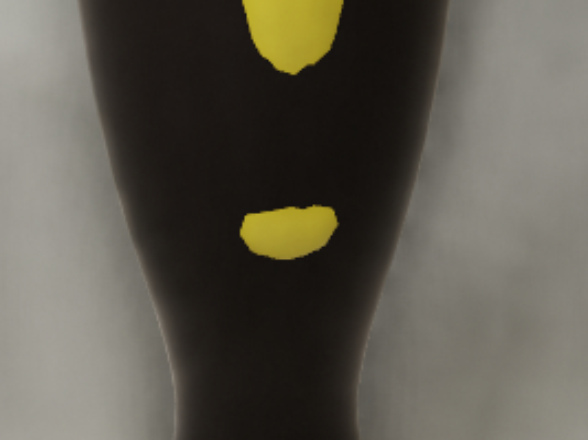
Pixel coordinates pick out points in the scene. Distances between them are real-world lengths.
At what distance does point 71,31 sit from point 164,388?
32 millimetres

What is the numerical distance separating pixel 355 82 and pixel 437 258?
0.04 metres

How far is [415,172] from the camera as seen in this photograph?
0.10 metres

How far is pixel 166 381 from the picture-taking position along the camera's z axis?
13.0 cm

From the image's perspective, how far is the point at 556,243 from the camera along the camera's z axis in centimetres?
12.3

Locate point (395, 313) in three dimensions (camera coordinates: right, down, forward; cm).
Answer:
(0.8, 0.7, 12.7)

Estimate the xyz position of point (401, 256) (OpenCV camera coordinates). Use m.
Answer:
(0.008, 0.003, 0.124)

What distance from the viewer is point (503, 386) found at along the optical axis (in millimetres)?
131

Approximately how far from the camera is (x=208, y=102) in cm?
9.1

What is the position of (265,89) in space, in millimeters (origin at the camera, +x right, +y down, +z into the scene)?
(-2, -7, 90)

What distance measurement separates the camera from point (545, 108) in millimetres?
117

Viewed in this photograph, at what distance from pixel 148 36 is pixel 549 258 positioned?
4.6 cm

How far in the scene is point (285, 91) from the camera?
0.09 meters

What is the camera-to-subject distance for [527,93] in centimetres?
11.6

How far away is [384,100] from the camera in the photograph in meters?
0.09

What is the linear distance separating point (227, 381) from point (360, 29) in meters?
0.03
